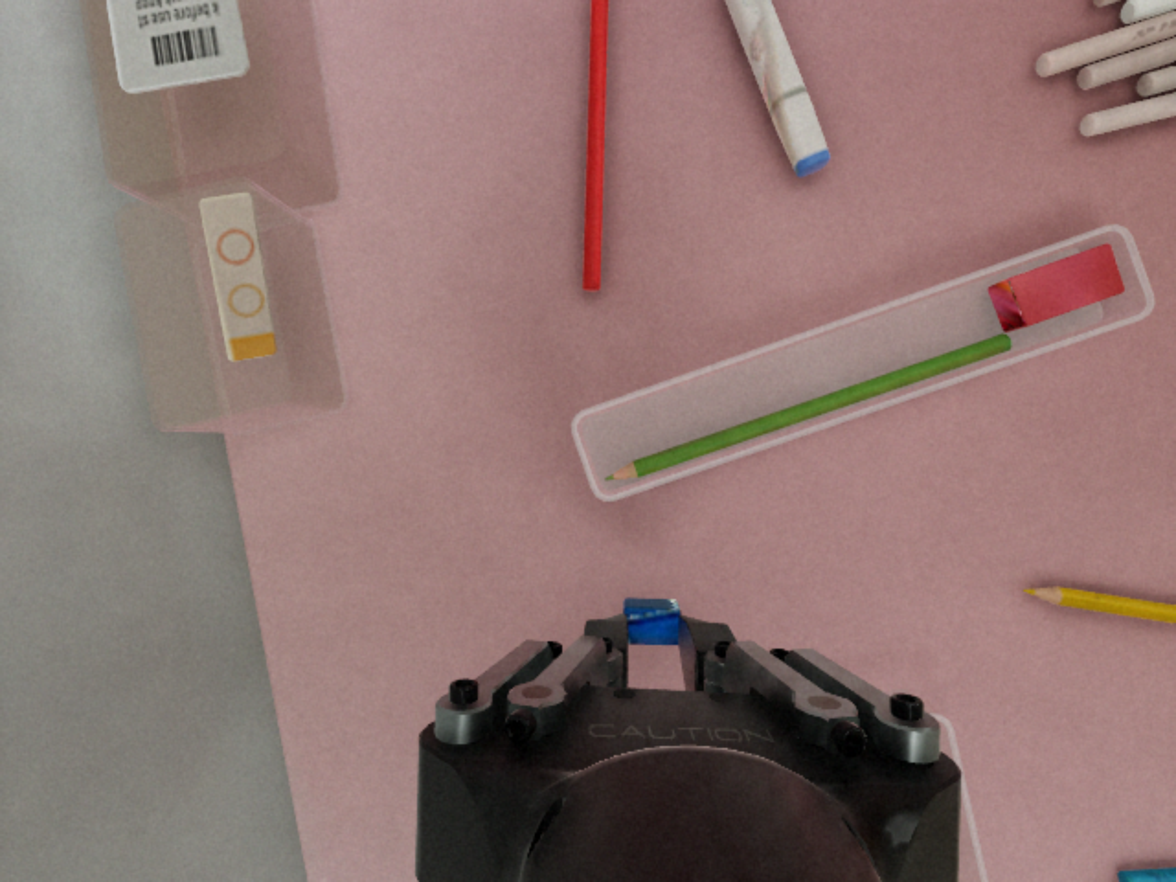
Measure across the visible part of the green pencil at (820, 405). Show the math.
Physical span: about 17.1 cm
Edge pixels: (604, 480), (1010, 340)
Span in the image = sqrt((1010 - 604)^2 + (480 - 340)^2) = 429 px
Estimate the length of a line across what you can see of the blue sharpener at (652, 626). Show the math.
Physical span: about 1.5 cm
Edge pixels: (652, 599), (652, 644)
Span in the image = 644 - 599 = 45 px
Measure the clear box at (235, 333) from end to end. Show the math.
Physical span: about 9.8 cm
Edge pixels: (207, 183), (255, 433)
Span in the image = sqrt((255 - 207)^2 + (433 - 183)^2) = 255 px
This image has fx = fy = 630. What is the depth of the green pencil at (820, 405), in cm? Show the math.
Distance from the camera = focal length * physical span / span in the image = 630 * 17.1 / 429 = 25.1 cm
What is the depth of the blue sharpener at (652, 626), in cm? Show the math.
Distance from the camera = focal length * physical span / span in the image = 630 * 1.5 / 45 = 21.0 cm
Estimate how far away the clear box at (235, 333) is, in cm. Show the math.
Distance from the camera = focal length * physical span / span in the image = 630 * 9.8 / 255 = 24.2 cm
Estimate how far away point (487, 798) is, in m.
0.097
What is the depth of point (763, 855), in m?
0.062
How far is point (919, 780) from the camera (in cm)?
10.0
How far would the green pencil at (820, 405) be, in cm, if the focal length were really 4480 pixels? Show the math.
Distance from the camera = focal length * physical span / span in the image = 4480 * 17.1 / 429 = 178.6 cm
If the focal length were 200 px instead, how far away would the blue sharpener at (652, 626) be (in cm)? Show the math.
Distance from the camera = focal length * physical span / span in the image = 200 * 1.5 / 45 = 6.7 cm
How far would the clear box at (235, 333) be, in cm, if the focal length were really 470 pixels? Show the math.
Distance from the camera = focal length * physical span / span in the image = 470 * 9.8 / 255 = 18.1 cm
